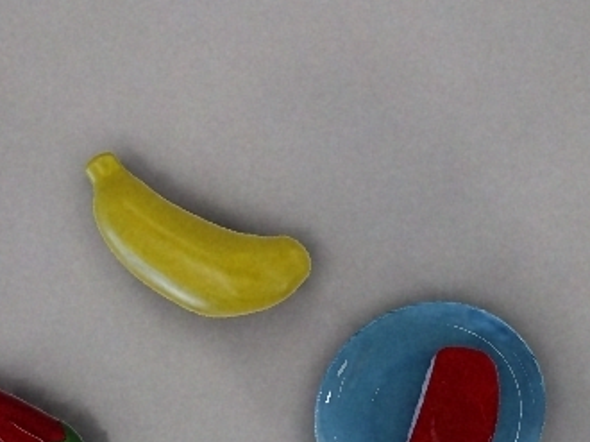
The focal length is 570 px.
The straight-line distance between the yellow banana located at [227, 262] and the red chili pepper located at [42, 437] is 10.7 centimeters.
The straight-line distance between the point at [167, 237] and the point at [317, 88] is 8.5 centimeters.
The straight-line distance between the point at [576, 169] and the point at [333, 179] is 10.3 centimeters.
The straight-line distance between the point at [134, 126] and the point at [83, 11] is 6.1 centimeters.
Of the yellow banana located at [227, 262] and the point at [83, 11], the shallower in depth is the yellow banana located at [227, 262].
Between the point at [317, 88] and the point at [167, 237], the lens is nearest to the point at [167, 237].
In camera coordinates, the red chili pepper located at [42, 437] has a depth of 20.2 centimeters.
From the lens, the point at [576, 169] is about 21.9 centimeters away.
